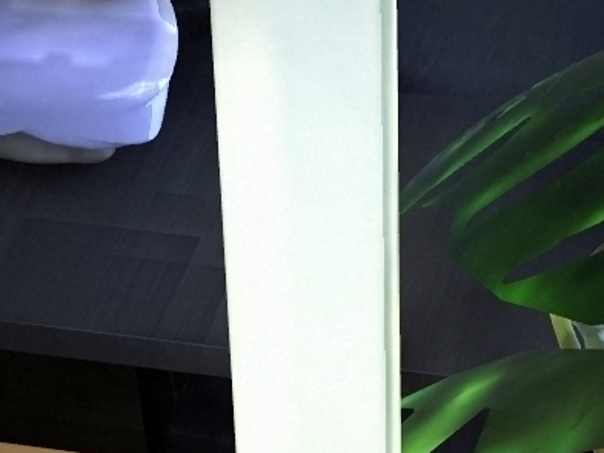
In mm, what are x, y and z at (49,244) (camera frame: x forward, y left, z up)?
(1773, 175, -13)

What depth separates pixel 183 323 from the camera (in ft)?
5.56

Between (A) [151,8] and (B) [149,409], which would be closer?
(A) [151,8]

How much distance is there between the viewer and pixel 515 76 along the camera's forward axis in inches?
76.16

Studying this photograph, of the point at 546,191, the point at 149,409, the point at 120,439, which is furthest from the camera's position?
the point at 120,439

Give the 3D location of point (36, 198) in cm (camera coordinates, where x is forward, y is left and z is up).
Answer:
(181.9, 18.9, 2.0)

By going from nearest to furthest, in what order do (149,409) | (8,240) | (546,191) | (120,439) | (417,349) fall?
1. (546,191)
2. (417,349)
3. (8,240)
4. (149,409)
5. (120,439)

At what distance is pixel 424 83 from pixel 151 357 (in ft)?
1.19

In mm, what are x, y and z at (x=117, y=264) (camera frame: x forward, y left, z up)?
(1751, 126, -26)

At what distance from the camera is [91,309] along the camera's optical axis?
171.1 centimetres

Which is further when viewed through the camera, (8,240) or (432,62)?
(432,62)

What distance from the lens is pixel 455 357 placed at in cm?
165.7

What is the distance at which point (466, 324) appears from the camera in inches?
66.34

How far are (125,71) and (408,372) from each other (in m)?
0.31

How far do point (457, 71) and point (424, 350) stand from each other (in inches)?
13.56

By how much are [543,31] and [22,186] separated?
43.5 cm

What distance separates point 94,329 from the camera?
169.3 cm

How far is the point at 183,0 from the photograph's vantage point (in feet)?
6.70

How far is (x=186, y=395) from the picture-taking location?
6.914 feet

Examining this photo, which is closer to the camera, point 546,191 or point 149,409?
point 546,191

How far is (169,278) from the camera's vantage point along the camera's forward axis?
5.697 feet

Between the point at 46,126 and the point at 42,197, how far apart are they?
5.4cm

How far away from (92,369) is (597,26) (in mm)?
1054
